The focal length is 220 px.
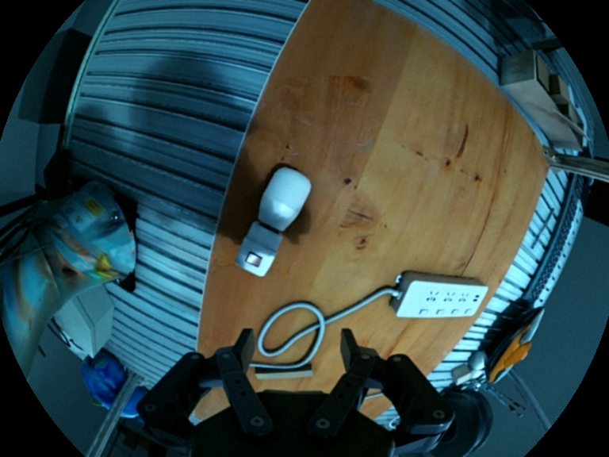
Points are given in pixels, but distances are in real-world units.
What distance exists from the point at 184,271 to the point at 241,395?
0.994ft

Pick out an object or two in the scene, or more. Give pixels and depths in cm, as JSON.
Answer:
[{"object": "cardboard box", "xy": [506, 85], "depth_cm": 20.9}, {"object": "white power strip", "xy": [419, 301], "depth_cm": 31.2}, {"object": "blue bag", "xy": [109, 380], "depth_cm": 34.7}, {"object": "white bulb holder", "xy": [260, 260], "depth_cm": 23.7}, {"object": "keyboard", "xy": [545, 261], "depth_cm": 32.8}]

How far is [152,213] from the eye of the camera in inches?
11.40

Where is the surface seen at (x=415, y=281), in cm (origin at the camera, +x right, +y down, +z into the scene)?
(17.1, 8.1, 29.9)

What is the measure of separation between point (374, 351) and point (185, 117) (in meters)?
0.343

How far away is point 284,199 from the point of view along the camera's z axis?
0.234m

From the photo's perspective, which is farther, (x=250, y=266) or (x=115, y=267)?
(x=115, y=267)

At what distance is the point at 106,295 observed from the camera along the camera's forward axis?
333 mm

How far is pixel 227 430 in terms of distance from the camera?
0.057 m

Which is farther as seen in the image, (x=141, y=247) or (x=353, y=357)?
(x=141, y=247)

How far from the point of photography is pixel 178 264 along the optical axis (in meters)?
0.318

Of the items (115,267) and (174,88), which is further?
(115,267)

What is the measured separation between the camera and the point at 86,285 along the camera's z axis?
0.689 ft

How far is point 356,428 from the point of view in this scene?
0.197 feet

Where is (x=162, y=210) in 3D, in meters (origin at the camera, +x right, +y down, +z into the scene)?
(-0.221, -0.028, 0.289)

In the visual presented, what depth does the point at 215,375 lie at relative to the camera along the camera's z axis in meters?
0.101

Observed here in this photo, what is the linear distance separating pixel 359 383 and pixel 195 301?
345 mm

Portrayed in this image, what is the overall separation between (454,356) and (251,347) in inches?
23.53
